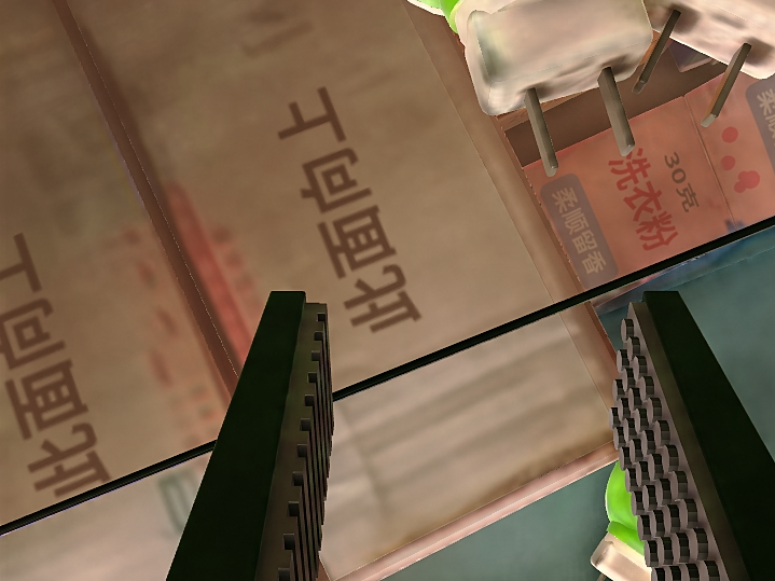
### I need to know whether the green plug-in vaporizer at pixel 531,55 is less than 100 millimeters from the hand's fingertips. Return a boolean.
True

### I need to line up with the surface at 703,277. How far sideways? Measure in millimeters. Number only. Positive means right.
+129

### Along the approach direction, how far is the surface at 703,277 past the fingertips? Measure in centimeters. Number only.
26.9

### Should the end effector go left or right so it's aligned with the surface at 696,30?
right

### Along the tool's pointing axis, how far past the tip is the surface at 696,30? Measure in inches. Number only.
1.9

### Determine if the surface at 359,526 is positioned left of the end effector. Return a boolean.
True

